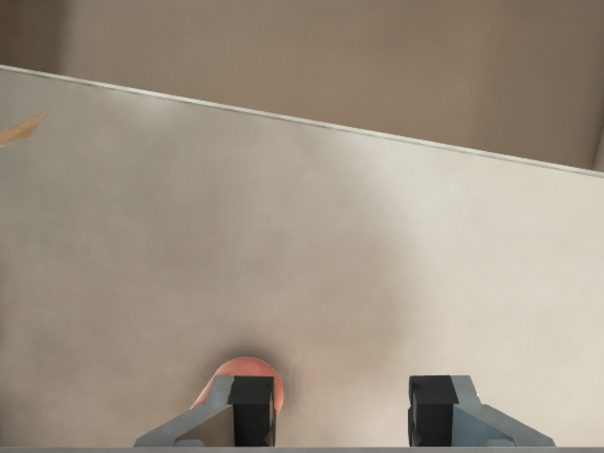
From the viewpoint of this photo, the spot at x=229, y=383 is 18 cm away.
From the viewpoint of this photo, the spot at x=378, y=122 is 56 cm away.
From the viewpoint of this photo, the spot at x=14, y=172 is 30 cm away.
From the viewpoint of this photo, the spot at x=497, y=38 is 54 cm away.
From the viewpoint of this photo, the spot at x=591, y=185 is 28 cm away.
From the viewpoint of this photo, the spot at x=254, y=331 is 30 cm away.
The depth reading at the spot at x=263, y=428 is 17 cm.
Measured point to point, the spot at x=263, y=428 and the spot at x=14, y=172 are 18 cm apart.
